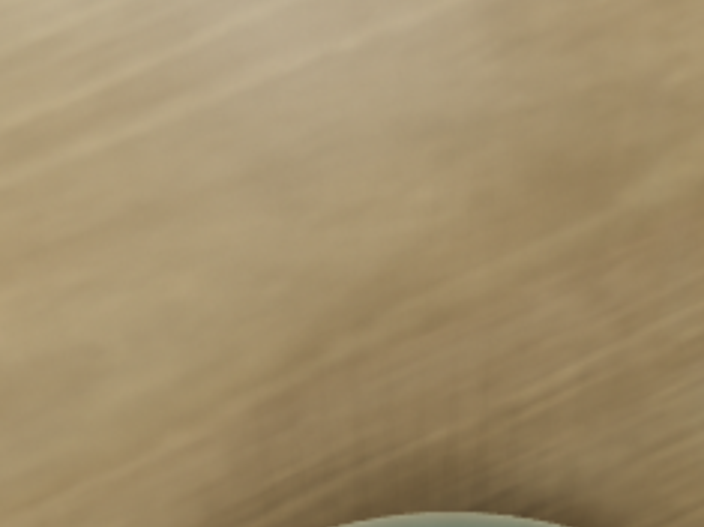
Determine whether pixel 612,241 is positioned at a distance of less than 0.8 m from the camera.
Yep
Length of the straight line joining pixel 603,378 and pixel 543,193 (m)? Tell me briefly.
From pixel 603,378 to pixel 543,193 it is 0.041 m.
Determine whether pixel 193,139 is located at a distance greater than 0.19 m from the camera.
Yep
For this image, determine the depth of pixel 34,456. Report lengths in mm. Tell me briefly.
The distance between the lens and pixel 34,456 is 399 mm.
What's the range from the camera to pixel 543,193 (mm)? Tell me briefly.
In this image, the depth of pixel 543,193 is roughly 404 mm.
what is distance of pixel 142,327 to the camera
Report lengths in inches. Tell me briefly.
Seen from the camera, pixel 142,327 lies at a depth of 15.7 in.
